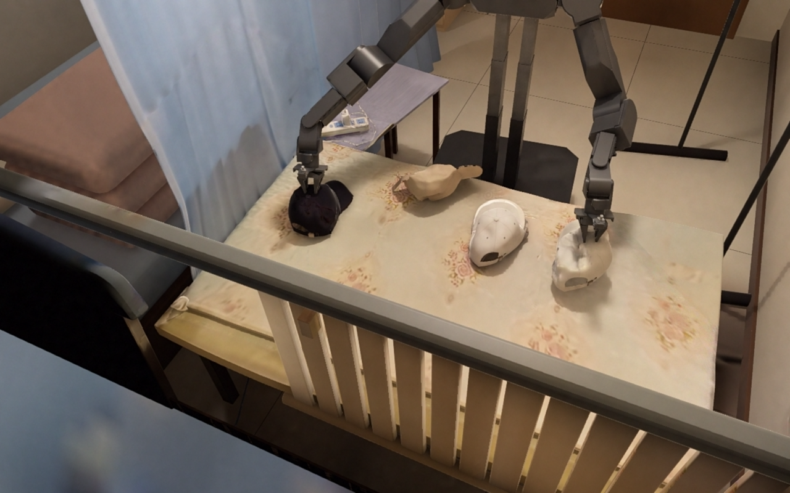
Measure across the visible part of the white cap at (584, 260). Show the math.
Physical size ~ 15.6 cm
Edges: (556, 250), (607, 269)
Apparent size = sqrt((607 - 556)**2 + (269 - 250)**2) = 54 px
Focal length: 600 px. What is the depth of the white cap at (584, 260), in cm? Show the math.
Distance = focal length * physical size / apparent size = 600 * 15.6 / 54 = 173.3 cm
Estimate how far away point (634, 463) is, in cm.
113.9
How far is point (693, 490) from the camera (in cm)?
111.5
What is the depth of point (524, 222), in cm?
197.5
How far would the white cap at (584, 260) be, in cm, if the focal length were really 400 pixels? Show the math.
Distance = focal length * physical size / apparent size = 400 * 15.6 / 54 = 115.6 cm
